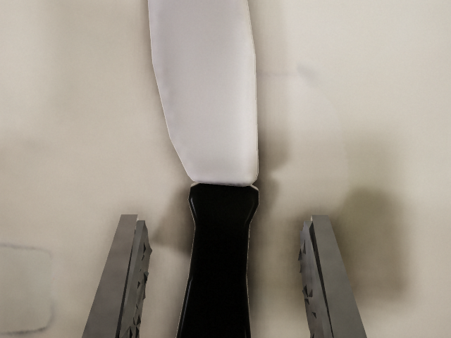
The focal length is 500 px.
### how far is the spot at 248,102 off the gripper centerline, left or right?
0.006 meters right.

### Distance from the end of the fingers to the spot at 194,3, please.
About 0.062 meters.

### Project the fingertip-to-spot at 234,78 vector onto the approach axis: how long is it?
About 0.022 meters.

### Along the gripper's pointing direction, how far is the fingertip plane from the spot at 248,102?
About 0.019 meters.

